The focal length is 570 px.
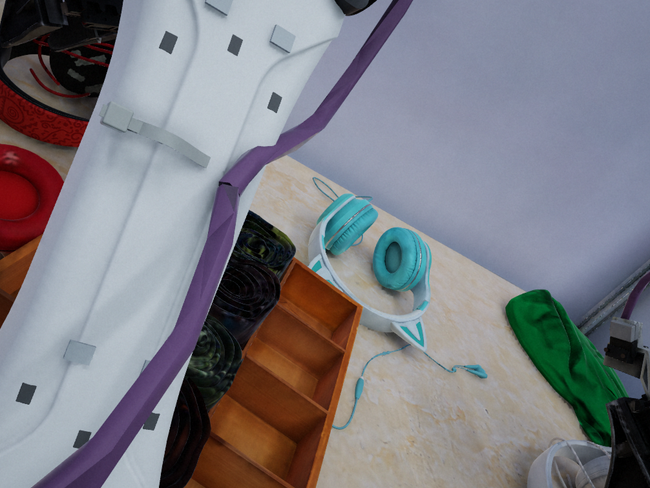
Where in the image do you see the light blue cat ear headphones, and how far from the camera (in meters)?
(345, 218), 0.728 meters

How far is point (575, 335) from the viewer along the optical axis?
3.064ft

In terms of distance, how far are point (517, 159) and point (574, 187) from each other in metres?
0.128

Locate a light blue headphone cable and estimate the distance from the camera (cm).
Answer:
(359, 383), 59.0 cm

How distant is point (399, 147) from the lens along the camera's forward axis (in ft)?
3.091

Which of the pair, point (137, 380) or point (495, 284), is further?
point (495, 284)

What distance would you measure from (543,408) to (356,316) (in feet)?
1.241

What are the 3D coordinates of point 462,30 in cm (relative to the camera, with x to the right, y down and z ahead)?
(20.1, -31.3, 84.2)

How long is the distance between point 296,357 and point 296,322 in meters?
0.039

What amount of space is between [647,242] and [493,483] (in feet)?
2.298

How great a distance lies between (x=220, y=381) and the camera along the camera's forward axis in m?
0.411

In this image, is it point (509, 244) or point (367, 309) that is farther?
point (509, 244)

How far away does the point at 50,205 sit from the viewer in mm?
444

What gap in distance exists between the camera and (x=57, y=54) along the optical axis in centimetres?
65.3

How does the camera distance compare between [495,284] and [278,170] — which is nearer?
[278,170]

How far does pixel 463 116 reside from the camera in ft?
3.014

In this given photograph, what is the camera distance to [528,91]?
2.962 feet

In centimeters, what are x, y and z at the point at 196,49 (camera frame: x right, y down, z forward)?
(-3.6, -5.4, 15.9)

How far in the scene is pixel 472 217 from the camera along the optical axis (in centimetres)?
103.1
